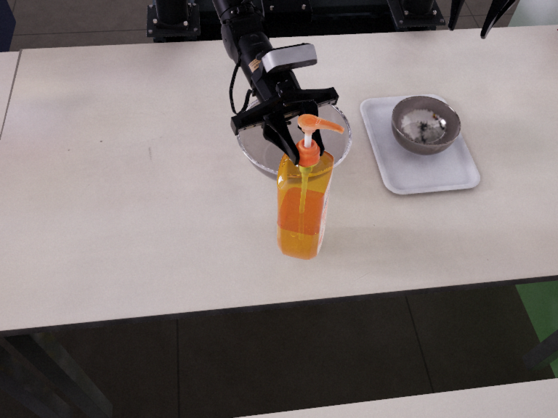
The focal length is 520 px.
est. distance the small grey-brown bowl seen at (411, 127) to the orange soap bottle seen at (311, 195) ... 44 centimetres
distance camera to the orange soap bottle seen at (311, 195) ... 73 centimetres
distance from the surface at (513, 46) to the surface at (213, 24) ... 75 centimetres
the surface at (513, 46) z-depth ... 128 centimetres
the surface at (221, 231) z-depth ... 94 centimetres
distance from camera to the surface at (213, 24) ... 132 centimetres
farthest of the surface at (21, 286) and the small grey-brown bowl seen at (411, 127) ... the small grey-brown bowl seen at (411, 127)
